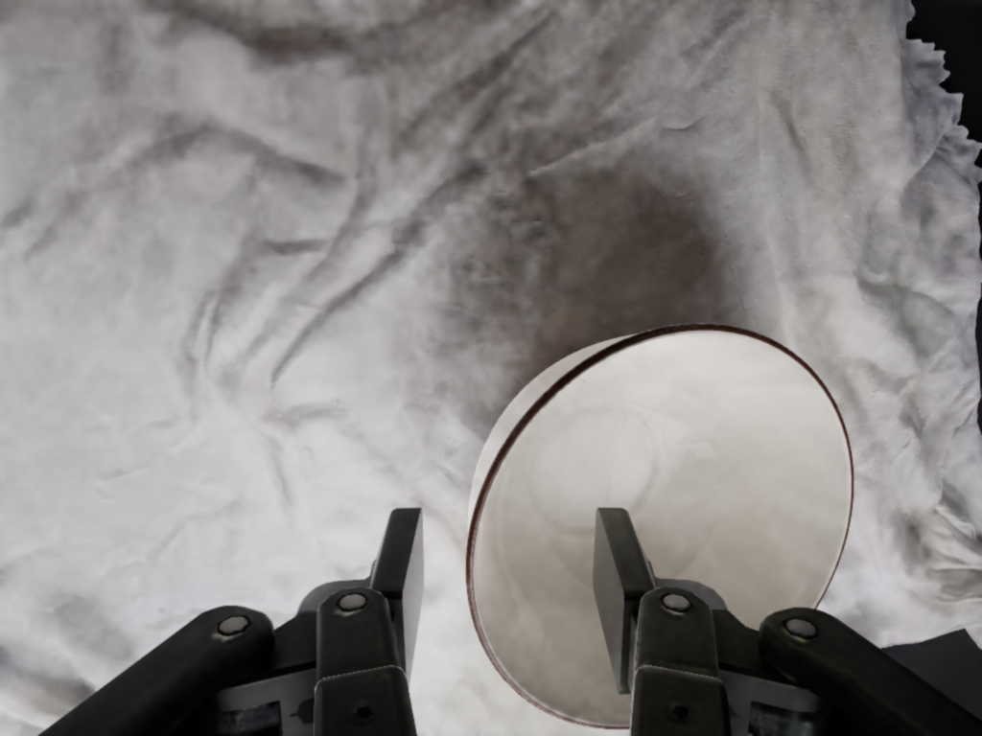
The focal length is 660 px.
In the image from the wrist camera, what shift lines the gripper up on the spot at pixel x=637, y=369? Answer in a sentence.
Answer: The lateral and vertical move bringing the gripper in line with the spot at pixel x=637, y=369 is 4.0 centimeters to the right and 3.0 centimeters up.
After going 8.9 centimeters forward, am I still short of the spot at pixel x=345, y=409? Reply YES or NO.
Answer: NO.
Can you confirm the jaws are lined up with the spot at pixel x=345, y=409 to within 3.4 centimeters? Reply YES or NO.
Answer: NO.
In the eye-in-hand camera, how far vertically is the spot at pixel x=440, y=13 from the gripper's approach line? Answer in a sentence.
Answer: The up/down offset of the spot at pixel x=440, y=13 from the tool axis, in the tool frame, is 12.8 centimeters up.
Camera view: the spot at pixel x=440, y=13 left or right of the gripper? Answer in a sentence.
Answer: In the photo, the spot at pixel x=440, y=13 is found to the left of the gripper.
Still short of the spot at pixel x=440, y=13 after the jaws advance 2.5 centimeters straight ahead? Reply YES or NO.
Answer: YES.
how far till the fingertips are even with the spot at pixel x=637, y=369
Answer in a sentence.
Answer: Along the tool axis, the spot at pixel x=637, y=369 sits beyond the tool tip by 4.9 centimeters.
